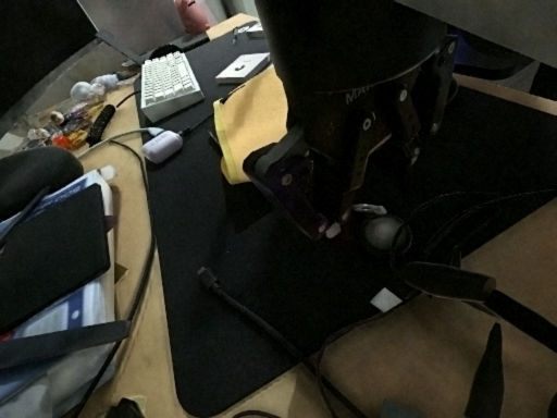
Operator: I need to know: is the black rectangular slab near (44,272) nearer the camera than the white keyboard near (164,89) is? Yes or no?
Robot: Yes
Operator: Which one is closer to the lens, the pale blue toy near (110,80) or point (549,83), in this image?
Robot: Of the pale blue toy near (110,80) and point (549,83), the shallower in depth is the pale blue toy near (110,80).
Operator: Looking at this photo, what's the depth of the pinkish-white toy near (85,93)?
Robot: From the lens, the pinkish-white toy near (85,93) is about 29.3 inches away.
